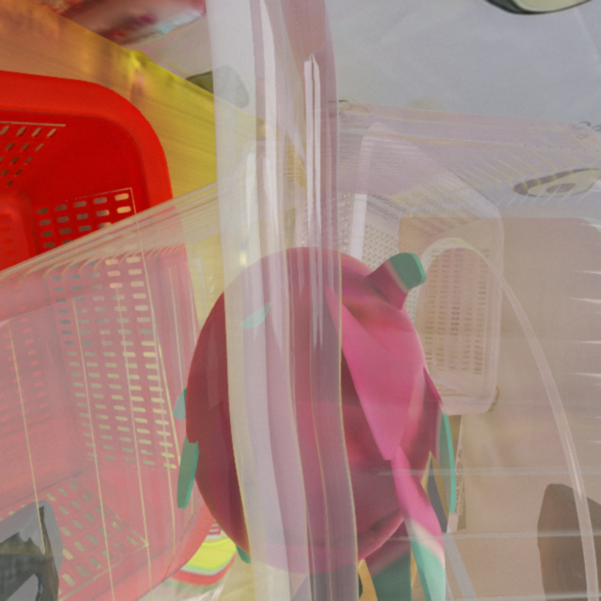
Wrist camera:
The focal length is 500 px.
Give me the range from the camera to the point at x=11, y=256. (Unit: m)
0.299 meters
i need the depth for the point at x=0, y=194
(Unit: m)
0.292 meters
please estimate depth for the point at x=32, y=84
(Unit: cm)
21.7 centimeters
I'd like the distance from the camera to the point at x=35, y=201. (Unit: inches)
11.8 inches
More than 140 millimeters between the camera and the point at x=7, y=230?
yes
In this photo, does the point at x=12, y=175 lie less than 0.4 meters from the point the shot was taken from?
yes
